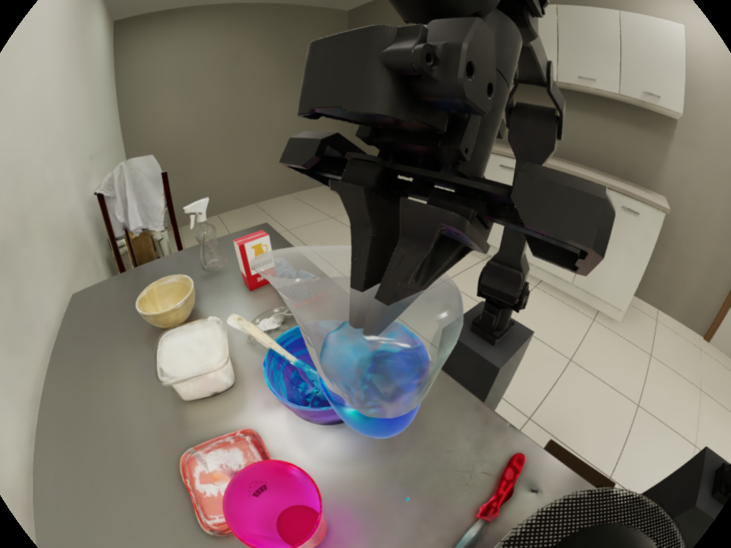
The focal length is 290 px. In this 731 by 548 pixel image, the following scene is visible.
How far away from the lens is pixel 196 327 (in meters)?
0.453

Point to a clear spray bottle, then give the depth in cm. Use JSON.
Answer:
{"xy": [213, 253], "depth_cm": 72.6}

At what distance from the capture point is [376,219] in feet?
0.478

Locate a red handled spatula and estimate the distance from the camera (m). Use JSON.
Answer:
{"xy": [485, 517], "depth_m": 0.243}

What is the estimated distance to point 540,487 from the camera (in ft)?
0.878

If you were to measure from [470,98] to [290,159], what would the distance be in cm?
12.5

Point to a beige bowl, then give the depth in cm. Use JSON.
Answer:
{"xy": [173, 301], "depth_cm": 59.2}

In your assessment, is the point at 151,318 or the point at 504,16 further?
the point at 151,318

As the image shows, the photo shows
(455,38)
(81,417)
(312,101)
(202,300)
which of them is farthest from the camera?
(202,300)

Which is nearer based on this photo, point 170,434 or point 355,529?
point 355,529

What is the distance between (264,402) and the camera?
1.348 feet

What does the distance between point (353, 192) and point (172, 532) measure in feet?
1.460

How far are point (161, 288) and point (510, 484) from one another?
0.763 m

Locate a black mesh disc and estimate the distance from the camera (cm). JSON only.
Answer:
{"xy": [567, 539], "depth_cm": 14.4}

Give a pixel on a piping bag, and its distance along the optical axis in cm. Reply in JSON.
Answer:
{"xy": [372, 379], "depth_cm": 13.1}

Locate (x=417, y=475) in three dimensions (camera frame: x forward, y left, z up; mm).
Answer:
(312, -66, -258)

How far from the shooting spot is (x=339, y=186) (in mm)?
143

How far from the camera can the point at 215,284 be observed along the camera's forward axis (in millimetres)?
691

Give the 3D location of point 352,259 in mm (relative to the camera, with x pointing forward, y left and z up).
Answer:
(154, 7, 8)

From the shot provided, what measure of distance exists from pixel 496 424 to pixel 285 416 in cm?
31.2

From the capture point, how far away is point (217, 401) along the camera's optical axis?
404 mm

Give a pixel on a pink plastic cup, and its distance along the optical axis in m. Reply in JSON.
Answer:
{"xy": [265, 494], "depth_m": 0.238}

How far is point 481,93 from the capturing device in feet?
0.251
